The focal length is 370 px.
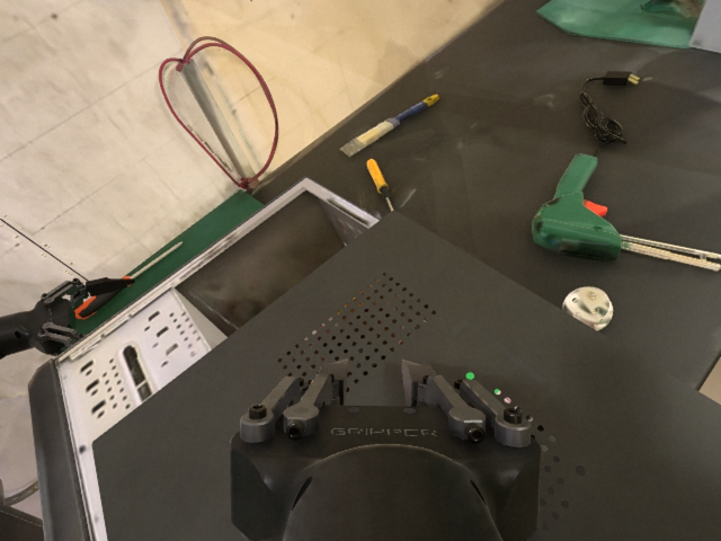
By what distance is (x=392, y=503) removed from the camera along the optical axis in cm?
6.7

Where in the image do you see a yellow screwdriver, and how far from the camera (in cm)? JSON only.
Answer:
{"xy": [379, 178], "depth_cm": 66.7}

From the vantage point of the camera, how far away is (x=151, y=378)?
338mm

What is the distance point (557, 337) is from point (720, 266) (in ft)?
1.003

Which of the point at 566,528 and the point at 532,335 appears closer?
the point at 566,528

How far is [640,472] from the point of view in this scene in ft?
0.654

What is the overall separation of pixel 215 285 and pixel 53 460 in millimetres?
220

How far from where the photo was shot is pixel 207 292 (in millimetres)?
460

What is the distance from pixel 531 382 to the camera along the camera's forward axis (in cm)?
24.4

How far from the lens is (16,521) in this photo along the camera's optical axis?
1.323 feet

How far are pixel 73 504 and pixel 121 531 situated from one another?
0.053 metres

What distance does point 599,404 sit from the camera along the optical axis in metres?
0.225

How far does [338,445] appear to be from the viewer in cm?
10.9

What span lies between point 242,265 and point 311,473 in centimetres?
41.2

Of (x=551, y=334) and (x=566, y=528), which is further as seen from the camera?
(x=551, y=334)

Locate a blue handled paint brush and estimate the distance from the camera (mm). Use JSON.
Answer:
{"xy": [362, 142], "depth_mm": 768}

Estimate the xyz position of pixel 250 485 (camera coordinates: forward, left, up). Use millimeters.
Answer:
(103, 30, -59)

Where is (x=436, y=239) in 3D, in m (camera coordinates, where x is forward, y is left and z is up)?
(0.345, -0.070, 0.029)

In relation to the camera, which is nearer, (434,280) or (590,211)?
(434,280)
